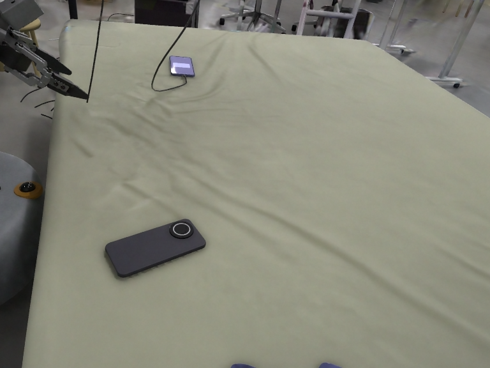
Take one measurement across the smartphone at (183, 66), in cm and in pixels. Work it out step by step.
Real span ≈ 8.1 cm
Edge pixels: (169, 65), (193, 67)
Span in the image = √((193 - 169)² + (67 - 65)²) = 24 px
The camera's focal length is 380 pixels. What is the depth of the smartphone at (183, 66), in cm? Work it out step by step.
Distance from the camera = focal length × real span / span in the image = 380 × 8.1 / 24 = 128.2 cm
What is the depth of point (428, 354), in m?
0.599
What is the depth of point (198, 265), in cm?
67.0
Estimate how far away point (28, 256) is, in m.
1.012
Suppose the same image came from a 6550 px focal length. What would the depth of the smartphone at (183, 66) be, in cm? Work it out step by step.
Distance from the camera = focal length × real span / span in the image = 6550 × 8.1 / 24 = 2210.6 cm
